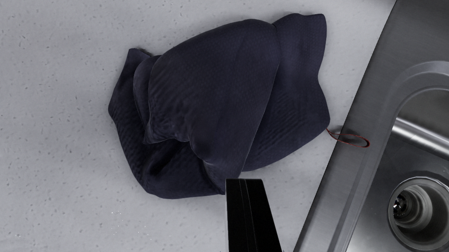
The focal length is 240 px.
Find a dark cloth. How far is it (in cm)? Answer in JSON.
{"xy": [244, 76], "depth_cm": 19.4}
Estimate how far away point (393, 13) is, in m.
0.253
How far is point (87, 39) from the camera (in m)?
0.252
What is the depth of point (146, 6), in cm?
25.6
